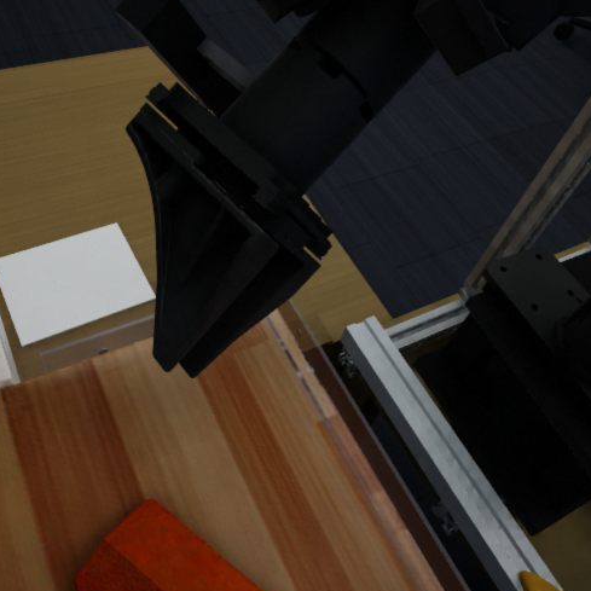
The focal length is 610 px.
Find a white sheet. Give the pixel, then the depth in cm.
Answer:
(54, 303), 61.6 cm

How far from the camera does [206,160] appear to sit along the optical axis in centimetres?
27.7

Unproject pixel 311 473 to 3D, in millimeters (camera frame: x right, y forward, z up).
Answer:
(10, 419, -119)

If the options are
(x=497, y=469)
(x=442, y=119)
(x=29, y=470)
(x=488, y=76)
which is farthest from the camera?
(x=488, y=76)

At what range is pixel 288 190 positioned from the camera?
0.26 metres

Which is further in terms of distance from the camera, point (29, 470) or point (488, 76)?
point (488, 76)

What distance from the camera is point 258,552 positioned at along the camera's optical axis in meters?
0.39

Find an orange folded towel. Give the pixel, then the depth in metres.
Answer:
(155, 550), 0.350 metres

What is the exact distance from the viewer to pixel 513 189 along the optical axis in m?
1.53

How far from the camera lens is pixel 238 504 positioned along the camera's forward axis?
39.8 centimetres

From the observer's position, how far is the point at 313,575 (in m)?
0.38

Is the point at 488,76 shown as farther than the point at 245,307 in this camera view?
Yes

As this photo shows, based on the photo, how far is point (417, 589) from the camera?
39.1cm

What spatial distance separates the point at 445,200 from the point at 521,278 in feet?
3.26

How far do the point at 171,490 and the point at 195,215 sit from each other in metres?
0.20

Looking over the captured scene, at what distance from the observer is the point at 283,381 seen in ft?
1.49

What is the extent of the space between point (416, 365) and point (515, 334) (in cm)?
10.9

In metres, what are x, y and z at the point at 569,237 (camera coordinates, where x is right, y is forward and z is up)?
(0.647, 1.468, 0.139)

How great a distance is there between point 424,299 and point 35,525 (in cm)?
101.8
